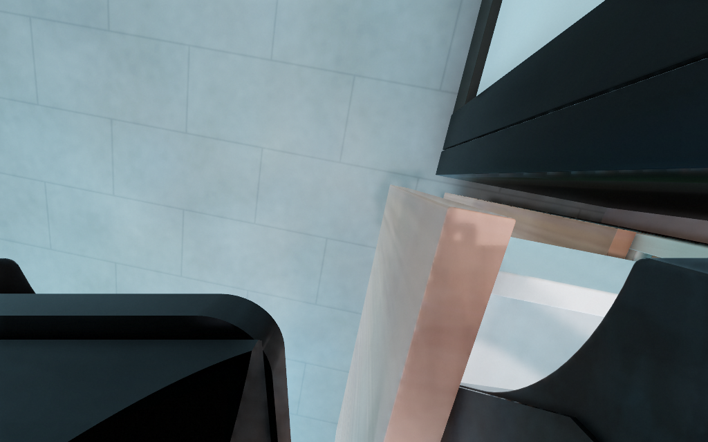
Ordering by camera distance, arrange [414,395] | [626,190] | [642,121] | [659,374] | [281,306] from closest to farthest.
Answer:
[659,374], [414,395], [642,121], [626,190], [281,306]

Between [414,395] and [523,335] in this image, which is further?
[523,335]

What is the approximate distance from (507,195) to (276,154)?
0.888 meters

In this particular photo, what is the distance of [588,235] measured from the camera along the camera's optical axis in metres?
0.260

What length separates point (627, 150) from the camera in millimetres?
222

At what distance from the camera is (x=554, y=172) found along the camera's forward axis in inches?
12.16

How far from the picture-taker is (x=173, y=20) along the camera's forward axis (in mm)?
803

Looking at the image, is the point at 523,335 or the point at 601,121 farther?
the point at 601,121

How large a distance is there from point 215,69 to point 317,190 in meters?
0.570

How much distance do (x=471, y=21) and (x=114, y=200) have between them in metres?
1.525

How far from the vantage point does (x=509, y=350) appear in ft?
0.740

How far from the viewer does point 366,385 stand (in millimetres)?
135

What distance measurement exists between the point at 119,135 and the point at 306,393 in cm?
137.1

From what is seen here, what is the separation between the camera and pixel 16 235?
101.2cm

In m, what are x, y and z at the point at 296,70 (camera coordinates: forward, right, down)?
(0.809, -0.204, -0.541)

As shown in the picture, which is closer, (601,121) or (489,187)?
(601,121)

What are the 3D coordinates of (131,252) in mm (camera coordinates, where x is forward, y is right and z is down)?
(992, -976, 138)

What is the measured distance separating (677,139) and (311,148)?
0.824 metres

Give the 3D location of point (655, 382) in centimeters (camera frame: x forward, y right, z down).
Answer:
(2.9, 3.8, 2.1)

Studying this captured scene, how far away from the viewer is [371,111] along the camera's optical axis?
32.26 inches

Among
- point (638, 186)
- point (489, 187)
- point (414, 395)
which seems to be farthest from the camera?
point (489, 187)

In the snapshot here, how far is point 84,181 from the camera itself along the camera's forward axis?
943 mm

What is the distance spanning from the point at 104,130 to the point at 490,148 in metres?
1.361
